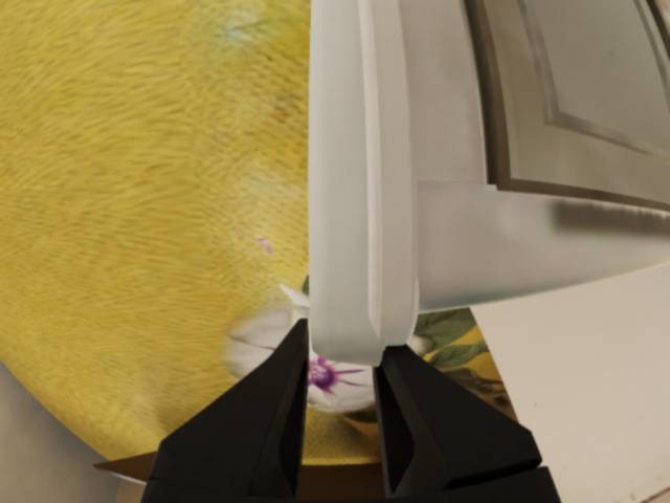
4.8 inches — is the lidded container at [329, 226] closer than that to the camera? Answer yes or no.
yes
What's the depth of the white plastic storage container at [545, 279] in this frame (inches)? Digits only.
3.4
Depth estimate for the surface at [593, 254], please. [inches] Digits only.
3.3
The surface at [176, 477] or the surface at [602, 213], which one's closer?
surface at [176, 477]
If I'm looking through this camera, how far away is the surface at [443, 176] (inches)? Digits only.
3.1
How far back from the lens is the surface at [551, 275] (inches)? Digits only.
3.4
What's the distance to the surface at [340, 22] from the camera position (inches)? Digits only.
3.1
